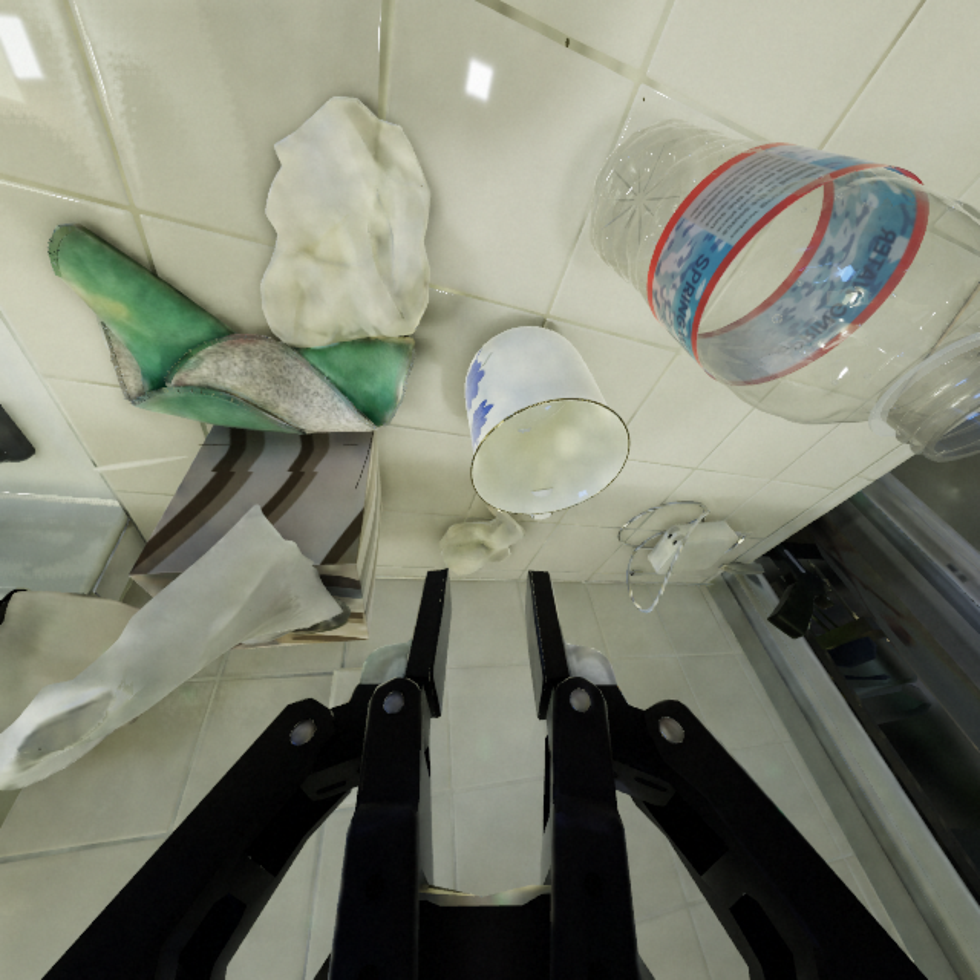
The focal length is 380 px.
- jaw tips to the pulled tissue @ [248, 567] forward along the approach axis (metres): 0.03
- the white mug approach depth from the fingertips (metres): 0.09
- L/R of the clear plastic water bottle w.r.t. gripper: right
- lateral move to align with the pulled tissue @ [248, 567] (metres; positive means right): -0.11
